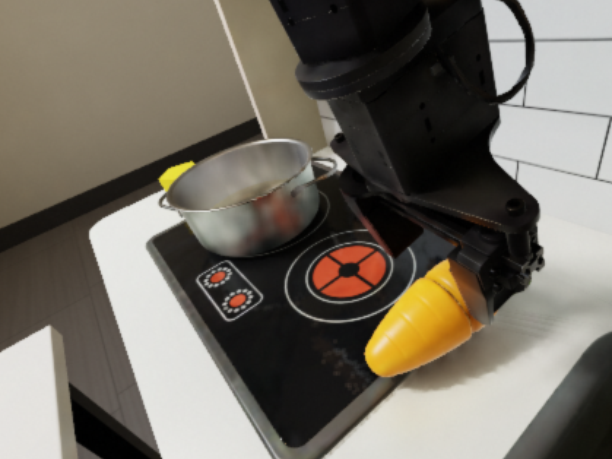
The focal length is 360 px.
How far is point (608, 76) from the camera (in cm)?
18.3
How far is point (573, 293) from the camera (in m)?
0.197
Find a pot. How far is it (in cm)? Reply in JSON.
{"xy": [238, 199], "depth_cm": 35.4}
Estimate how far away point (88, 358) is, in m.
1.036
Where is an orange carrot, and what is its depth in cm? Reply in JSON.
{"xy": [398, 341], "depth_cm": 16.1}
